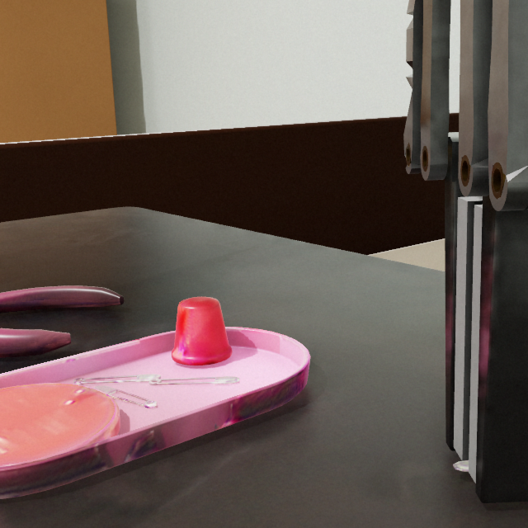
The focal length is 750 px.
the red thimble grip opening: 17 mm.
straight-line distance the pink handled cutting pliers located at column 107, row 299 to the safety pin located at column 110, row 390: 99 mm.
